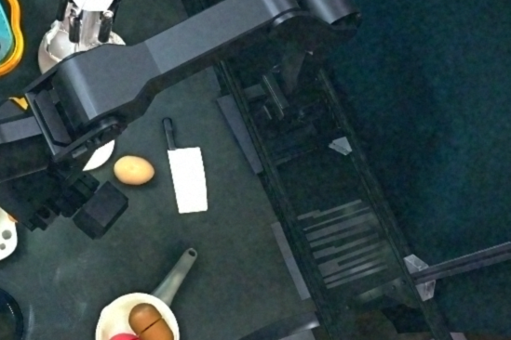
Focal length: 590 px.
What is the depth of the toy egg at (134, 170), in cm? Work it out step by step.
Real size ≈ 5.7 cm
Edge pixels: (114, 170), (153, 170)
Size in pixels = 153 − 114 = 39 px
Distance = focal length × real size / size in pixels = 590 × 5.7 / 39 = 86.2 cm
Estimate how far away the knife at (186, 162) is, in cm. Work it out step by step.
Real size ≈ 5.2 cm
Edge pixels: (170, 166), (201, 160)
Size in pixels = √((201 − 170)² + (166 − 160)²) = 32 px
Distance = focal length × real size / size in pixels = 590 × 5.2 / 32 = 95.9 cm
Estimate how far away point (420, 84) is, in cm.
93.4
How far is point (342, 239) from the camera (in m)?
0.968
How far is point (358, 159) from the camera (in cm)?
99.8
